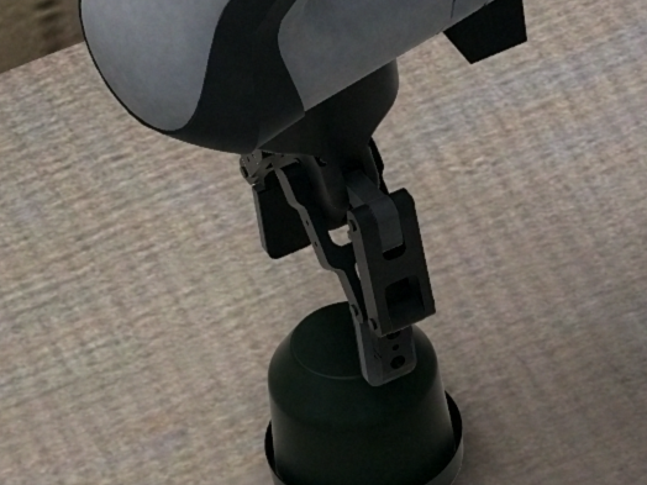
closer to camera (the spot at pixel (190, 126) vs the spot at pixel (226, 476)) = spot at pixel (190, 126)
closer to camera (the spot at pixel (396, 330) vs the spot at pixel (106, 177)) = spot at pixel (396, 330)
closer to camera (the spot at pixel (99, 193) vs the spot at pixel (372, 52)) = spot at pixel (372, 52)
camera depth of the spot at pixel (84, 458) (meters) = 2.1
